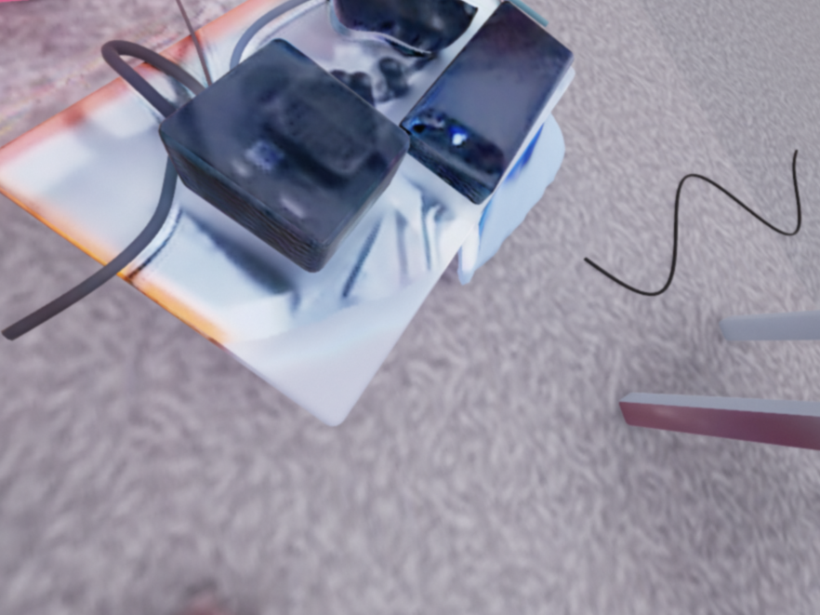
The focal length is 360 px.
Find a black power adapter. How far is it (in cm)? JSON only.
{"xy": [294, 195], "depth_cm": 13.5}
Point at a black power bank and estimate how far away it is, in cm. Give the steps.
Pixel: (491, 76)
Opposite edges: (446, 67), (528, 133)
Apparent size = sqrt((528 - 446)^2 + (133 - 67)^2) = 105 px
Real size: about 6.3 cm
Distance = focal length * real size / apparent size = 360 * 6.3 / 105 = 21.6 cm
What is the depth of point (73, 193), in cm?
15.0
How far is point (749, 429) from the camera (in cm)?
32.7
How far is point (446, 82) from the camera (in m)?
0.210
